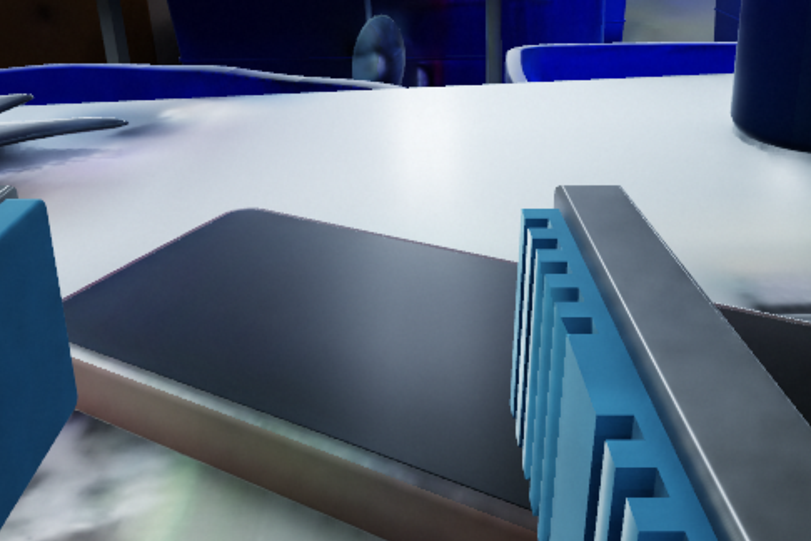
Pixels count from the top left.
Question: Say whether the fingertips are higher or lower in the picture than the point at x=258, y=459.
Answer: The fingertips are higher in the picture.

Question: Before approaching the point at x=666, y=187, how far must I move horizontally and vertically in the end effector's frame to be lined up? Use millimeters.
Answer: It's 100 millimeters right and 62 millimeters down.

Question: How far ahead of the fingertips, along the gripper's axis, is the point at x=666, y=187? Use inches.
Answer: 7.4 inches.

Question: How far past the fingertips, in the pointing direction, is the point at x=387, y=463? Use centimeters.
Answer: Around 3.7 centimeters to go.

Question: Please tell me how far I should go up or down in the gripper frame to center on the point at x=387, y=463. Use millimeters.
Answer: Go 49 millimeters down.

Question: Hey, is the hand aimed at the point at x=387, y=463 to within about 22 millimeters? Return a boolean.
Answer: false

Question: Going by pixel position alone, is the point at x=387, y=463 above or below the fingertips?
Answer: The point at x=387, y=463 appears below the fingertips in the camera image.

